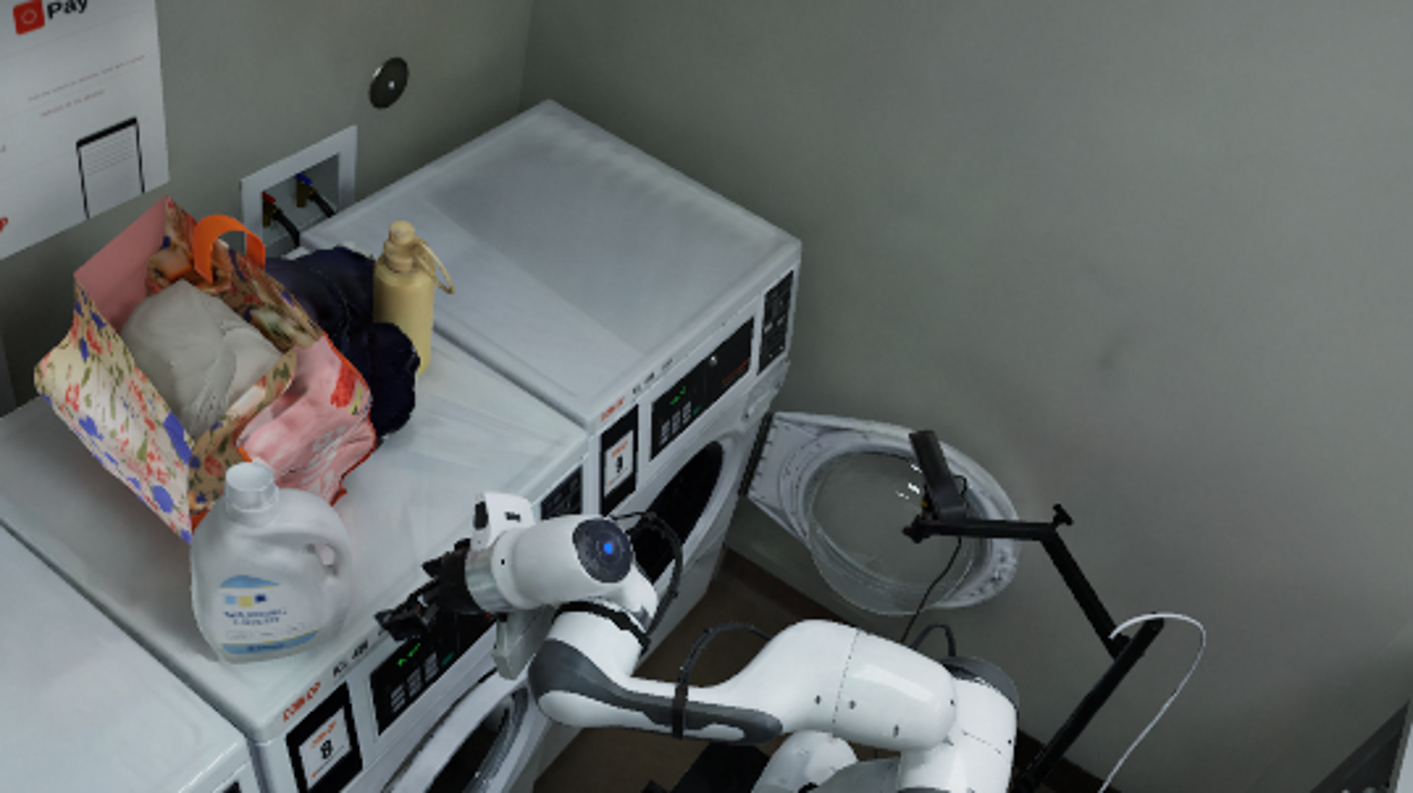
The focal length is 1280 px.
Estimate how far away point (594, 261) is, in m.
2.312
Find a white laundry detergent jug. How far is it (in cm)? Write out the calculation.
Pixel: (284, 600)
Edge pixels: (191, 575), (351, 575)
Size in the image = 351 − 191 = 160 px
Physical size ≈ 19.2 cm
Distance from the camera = focal length × physical size / size in the image = 1280 × 19.2 / 160 = 153.6 cm
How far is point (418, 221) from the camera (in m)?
2.302
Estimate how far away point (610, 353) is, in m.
2.142
